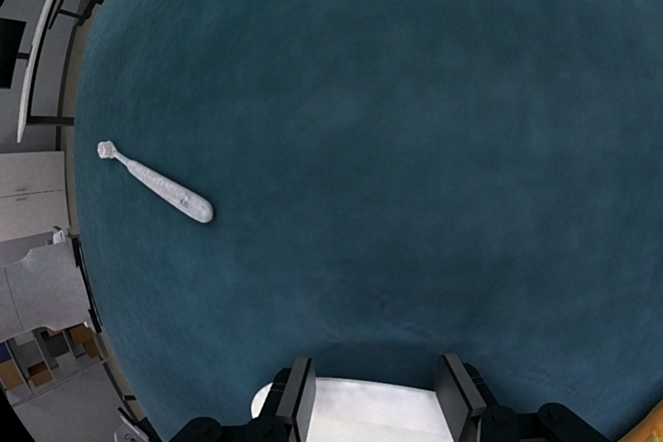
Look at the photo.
forward reach from the fingertips to the white toothbrush seen at (194, 204) (millimeters) = 57
Fingers up or down in cam image for the white toothbrush seen at (194, 204) = up
the white toothbrush seen at (194, 204) lateral displacement from the jaws (millimeters) = left by 108
